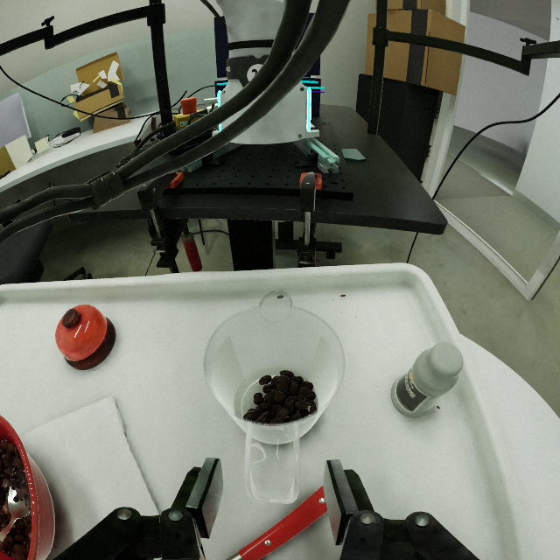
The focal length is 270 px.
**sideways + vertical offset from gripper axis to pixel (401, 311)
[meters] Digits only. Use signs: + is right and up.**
(0.137, 0.058)

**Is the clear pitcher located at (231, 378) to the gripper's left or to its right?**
left

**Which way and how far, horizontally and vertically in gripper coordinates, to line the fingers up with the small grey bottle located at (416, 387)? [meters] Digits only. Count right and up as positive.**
(0.106, 0.013)

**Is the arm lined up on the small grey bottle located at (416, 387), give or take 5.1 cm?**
No

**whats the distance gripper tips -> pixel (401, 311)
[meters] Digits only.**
0.227

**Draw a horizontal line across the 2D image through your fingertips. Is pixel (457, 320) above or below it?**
Above

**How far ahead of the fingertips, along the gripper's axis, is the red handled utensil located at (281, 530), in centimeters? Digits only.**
1.9

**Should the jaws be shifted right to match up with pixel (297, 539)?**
Yes

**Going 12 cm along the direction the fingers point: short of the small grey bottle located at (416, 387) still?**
No

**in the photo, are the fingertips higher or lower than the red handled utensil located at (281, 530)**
Higher

